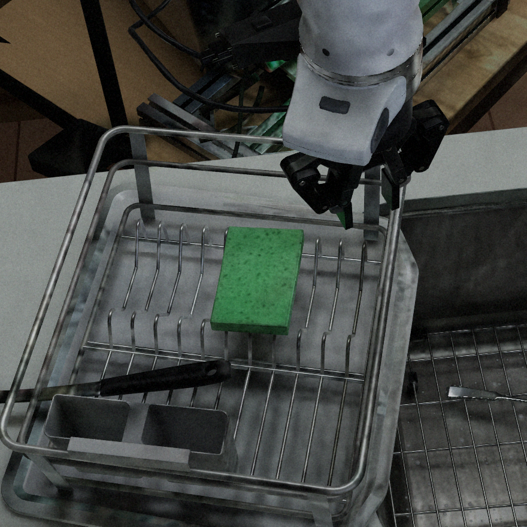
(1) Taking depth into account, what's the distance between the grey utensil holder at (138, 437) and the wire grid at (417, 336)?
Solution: 55.2 cm
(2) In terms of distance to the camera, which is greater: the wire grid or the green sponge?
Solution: the wire grid
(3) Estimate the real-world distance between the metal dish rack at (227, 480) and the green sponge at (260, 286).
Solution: 23.5 cm
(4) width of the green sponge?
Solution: 7.7 cm
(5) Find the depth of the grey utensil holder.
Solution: 99.9 cm
